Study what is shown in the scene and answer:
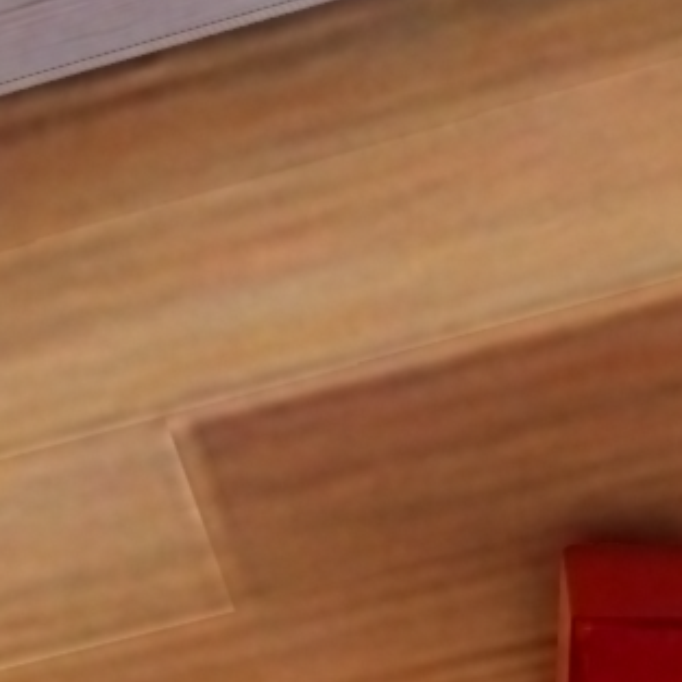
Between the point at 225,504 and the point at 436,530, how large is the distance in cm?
3.1

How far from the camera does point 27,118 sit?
179 mm

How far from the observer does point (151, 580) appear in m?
0.190

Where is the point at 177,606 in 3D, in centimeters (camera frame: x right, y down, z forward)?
(-2.5, 4.0, 19.0)

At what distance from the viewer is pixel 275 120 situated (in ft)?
0.574

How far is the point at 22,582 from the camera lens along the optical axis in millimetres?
192

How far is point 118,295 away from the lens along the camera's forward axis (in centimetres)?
18.2

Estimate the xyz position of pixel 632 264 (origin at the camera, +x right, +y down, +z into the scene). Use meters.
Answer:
(0.040, -0.011, 0.173)

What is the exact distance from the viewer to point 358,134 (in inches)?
6.85

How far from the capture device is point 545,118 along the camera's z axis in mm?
171

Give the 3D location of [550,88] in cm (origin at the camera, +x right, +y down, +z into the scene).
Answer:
(2.8, -3.3, 17.0)

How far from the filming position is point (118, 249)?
0.593 ft

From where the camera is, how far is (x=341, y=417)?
0.182 m
